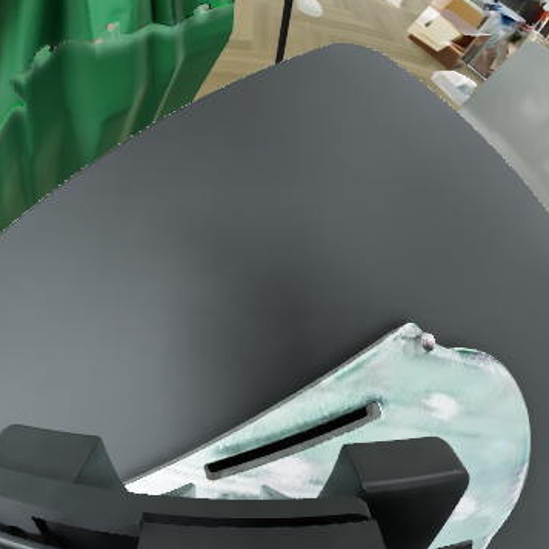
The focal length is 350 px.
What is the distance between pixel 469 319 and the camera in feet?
0.764

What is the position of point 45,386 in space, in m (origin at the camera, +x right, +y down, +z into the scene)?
(-0.139, 0.066, 0.173)

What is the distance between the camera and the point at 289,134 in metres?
0.265

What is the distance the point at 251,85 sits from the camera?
0.283m

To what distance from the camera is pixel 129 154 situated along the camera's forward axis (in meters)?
0.239

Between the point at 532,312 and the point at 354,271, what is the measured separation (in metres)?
0.175

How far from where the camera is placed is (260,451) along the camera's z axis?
18.1 cm

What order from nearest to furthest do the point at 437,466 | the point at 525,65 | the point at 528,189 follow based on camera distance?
1. the point at 437,466
2. the point at 528,189
3. the point at 525,65

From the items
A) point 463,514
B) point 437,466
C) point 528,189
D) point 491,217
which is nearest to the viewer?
point 437,466

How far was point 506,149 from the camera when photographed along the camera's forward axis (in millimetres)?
512

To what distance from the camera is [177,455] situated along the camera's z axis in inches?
6.81

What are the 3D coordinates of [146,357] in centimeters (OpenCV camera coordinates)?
(-7.4, 4.8, 19.0)

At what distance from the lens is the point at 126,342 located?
191 mm

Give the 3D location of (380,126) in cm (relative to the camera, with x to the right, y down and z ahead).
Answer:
(9.6, -13.2, 28.6)

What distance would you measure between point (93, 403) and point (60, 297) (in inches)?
2.83

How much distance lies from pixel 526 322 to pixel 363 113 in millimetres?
227

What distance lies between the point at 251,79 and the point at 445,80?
467 mm

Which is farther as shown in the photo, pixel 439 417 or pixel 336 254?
pixel 336 254

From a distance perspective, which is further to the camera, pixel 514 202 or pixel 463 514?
pixel 514 202

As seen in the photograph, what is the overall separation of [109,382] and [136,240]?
9.2 cm

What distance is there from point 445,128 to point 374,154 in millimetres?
107

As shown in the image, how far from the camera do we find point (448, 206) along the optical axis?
266mm

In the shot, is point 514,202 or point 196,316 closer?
point 196,316
